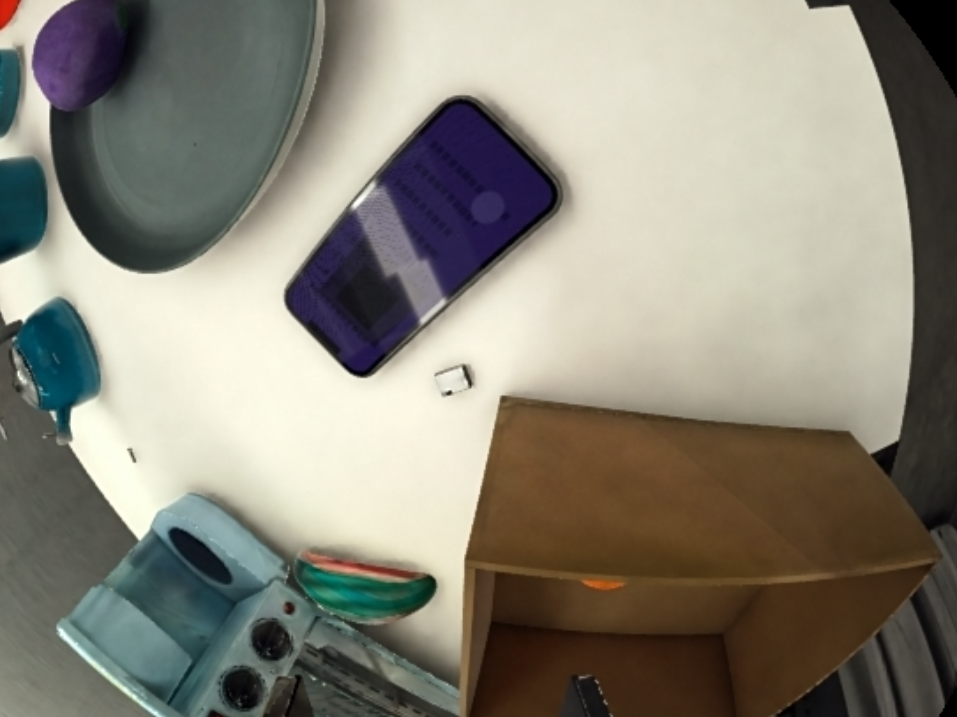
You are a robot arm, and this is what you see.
The horizontal offset in the image from the tool tip to the brown cardboard box @ x=701, y=620 is 0.236 m to the right.
The planar move that aligns the end effector with the purple toy @ x=92, y=73 is 0.215 m to the left and 0.275 m up.
The gripper is lined up with the teal kettle @ x=71, y=352 once it moves 0.351 m to the left and 0.087 m up.
The TCP, moving up or down in the tool frame to center on the phone @ x=384, y=239, needs to go 0.140 m up.
For alignment with the phone @ x=384, y=239, the direction of travel is left.
The gripper is lined up with the grey plate @ x=198, y=78 once it moves 0.140 m to the left and 0.255 m up.
The watermelon toy @ x=394, y=603 lies roughly 0.220 m from the fingertips.
